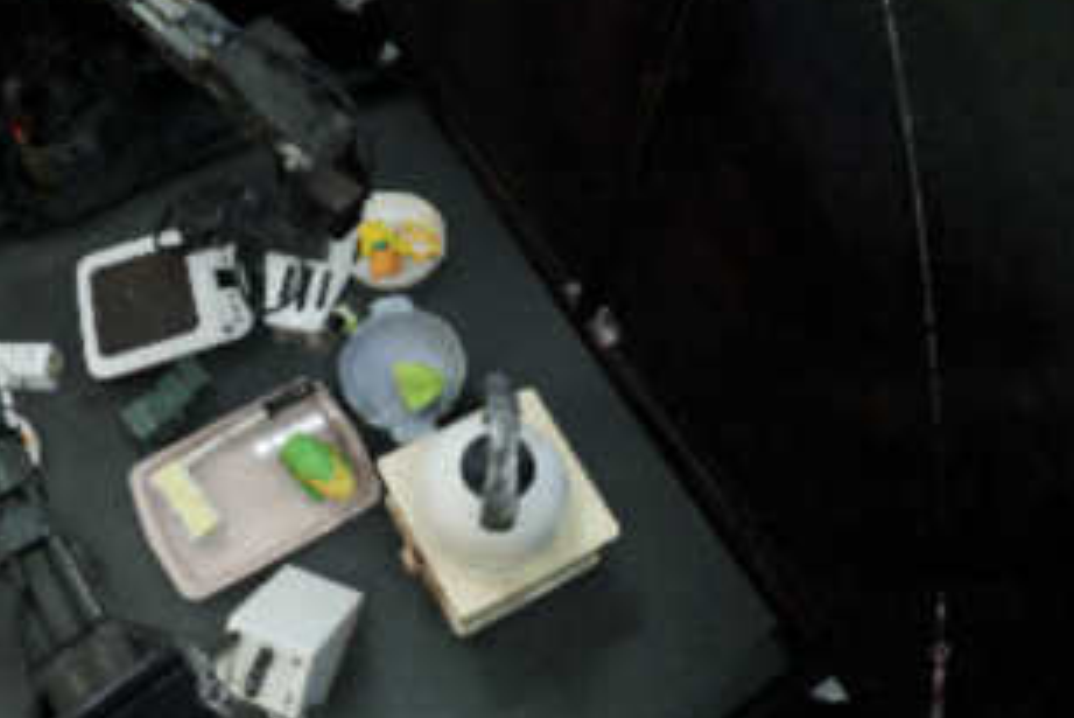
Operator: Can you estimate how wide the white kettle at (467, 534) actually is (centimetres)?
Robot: 11.9
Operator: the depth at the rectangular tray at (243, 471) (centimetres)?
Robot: 73.2
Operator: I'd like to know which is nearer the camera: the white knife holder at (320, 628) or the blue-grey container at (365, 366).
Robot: white knife holder
